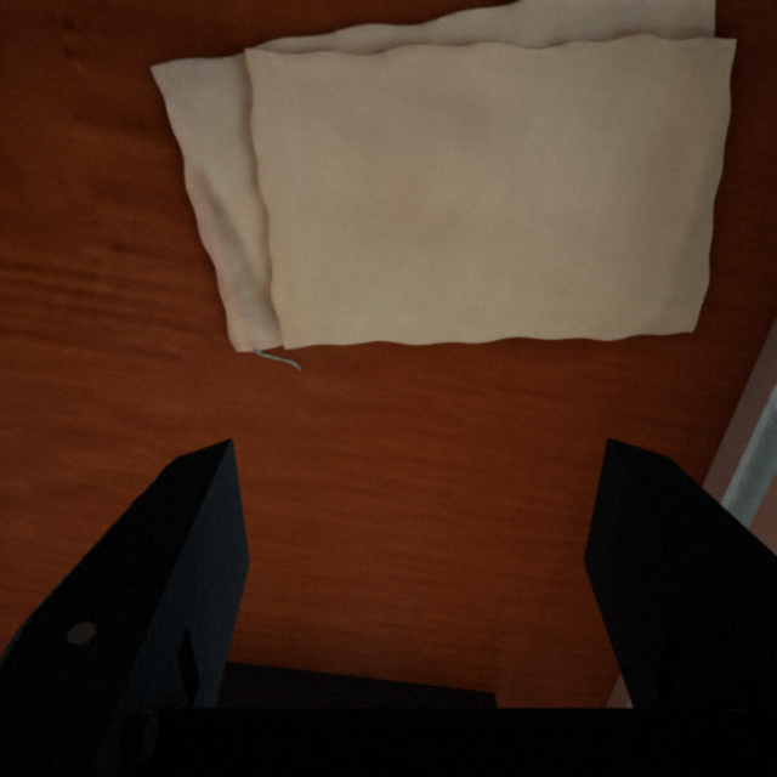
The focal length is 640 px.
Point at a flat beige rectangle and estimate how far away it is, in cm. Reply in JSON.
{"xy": [508, 200], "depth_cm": 14.7}
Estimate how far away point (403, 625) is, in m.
0.221
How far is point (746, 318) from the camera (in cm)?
16.5
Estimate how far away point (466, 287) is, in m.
0.157
